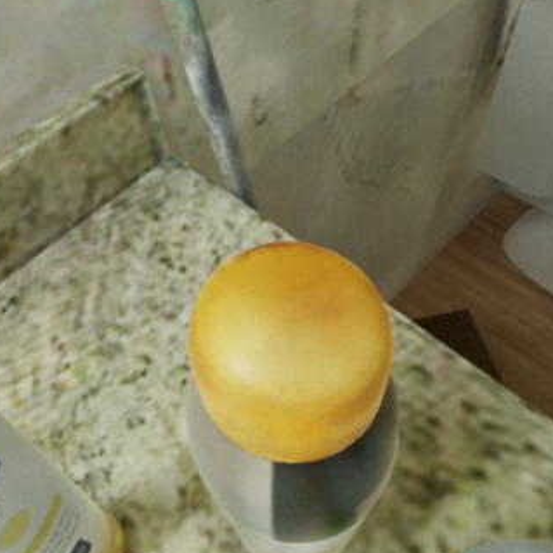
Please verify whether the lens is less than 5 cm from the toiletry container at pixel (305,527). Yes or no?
no
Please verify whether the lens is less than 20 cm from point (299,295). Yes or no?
yes
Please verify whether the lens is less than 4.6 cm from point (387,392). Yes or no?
no
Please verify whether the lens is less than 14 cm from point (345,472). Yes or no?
yes
